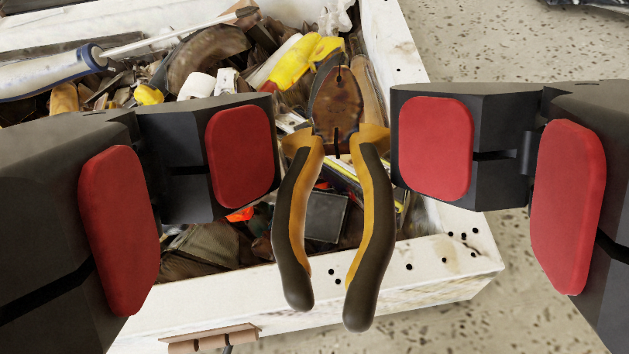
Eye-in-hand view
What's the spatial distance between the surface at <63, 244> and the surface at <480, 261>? 19 cm.
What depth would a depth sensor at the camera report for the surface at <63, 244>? 6 cm.
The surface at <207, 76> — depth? 23 cm.
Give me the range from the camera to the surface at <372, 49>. 33 cm.
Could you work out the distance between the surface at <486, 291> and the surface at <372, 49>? 22 cm.
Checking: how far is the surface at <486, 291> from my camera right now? 26 cm.
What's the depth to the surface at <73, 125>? 9 cm.
